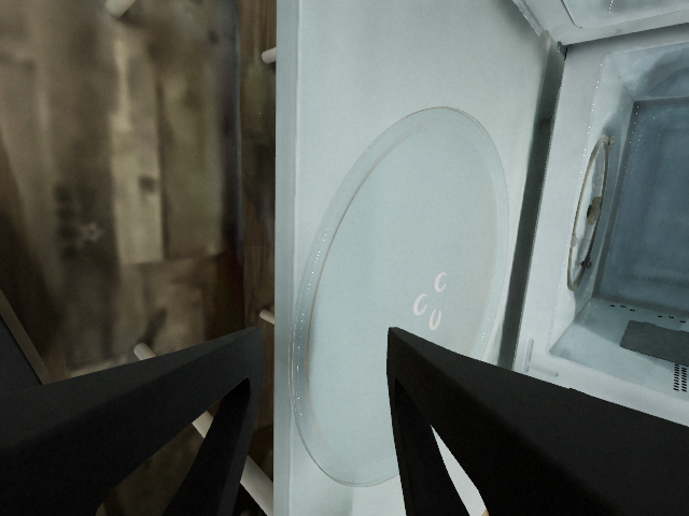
Q: Say how far the tool tip is from pixel (x=367, y=47). Reply in plain English.
A: The fingertips are 140 mm from pixel (x=367, y=47).
Q: How far must I push the gripper forward so the fingertips line up with pixel (x=505, y=297)? Reply in plain English.
A: Close to 267 mm.
Q: How far do the arm's fingertips sit from pixel (x=608, y=81)? Reply in plain English.
A: About 387 mm from pixel (x=608, y=81).
Q: Is pixel (x=505, y=297) left or right of the gripper, and by how much? Reply in plain English.
A: I'd say 184 mm to the right.
